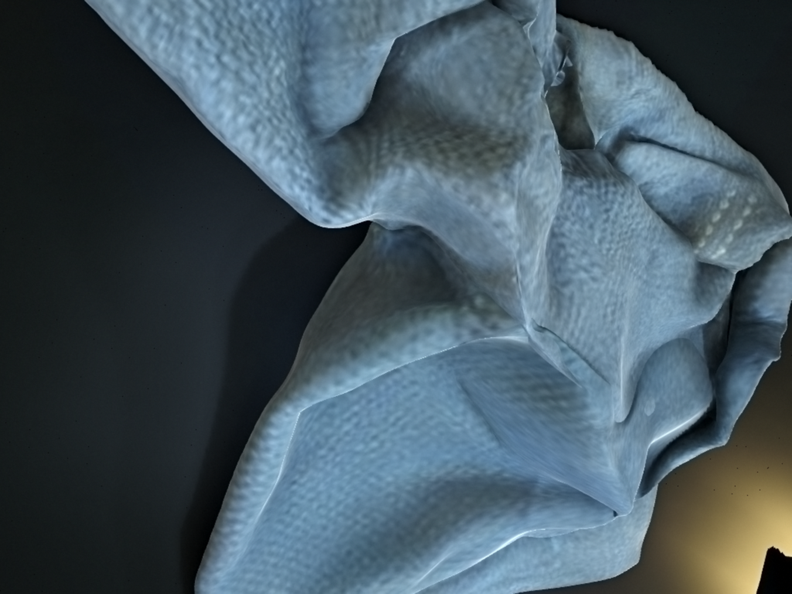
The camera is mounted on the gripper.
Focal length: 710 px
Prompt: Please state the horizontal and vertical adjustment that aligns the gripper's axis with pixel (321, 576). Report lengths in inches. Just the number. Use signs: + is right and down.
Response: [-1.1, +6.7]

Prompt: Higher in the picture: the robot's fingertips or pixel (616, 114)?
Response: pixel (616, 114)

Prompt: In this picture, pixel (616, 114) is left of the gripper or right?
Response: right

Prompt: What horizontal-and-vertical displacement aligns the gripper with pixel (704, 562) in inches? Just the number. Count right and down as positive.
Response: [+6.7, +9.0]

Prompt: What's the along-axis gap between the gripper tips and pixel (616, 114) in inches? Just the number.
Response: 7.9

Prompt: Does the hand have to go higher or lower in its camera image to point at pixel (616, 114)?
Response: up

